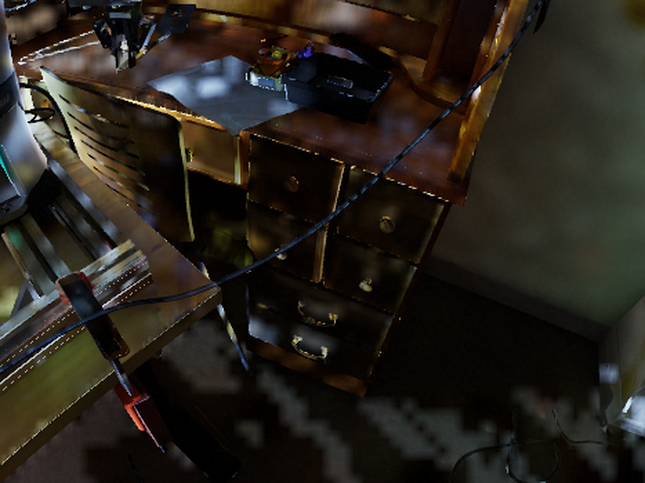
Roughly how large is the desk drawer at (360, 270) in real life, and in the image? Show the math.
Physical size ≈ 16.6 cm
Edges: (328, 258), (408, 289)
Size in the image = √((408 - 328)² + (289 - 258)²) = 86 px
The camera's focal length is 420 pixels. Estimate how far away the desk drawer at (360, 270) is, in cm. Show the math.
Distance = focal length × physical size / size in the image = 420 × 16.6 / 86 = 81.1 cm
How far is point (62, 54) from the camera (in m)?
0.741
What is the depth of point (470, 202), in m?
1.325
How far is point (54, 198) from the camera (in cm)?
41.0
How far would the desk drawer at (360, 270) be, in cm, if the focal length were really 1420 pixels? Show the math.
Distance = focal length × physical size / size in the image = 1420 × 16.6 / 86 = 274.1 cm
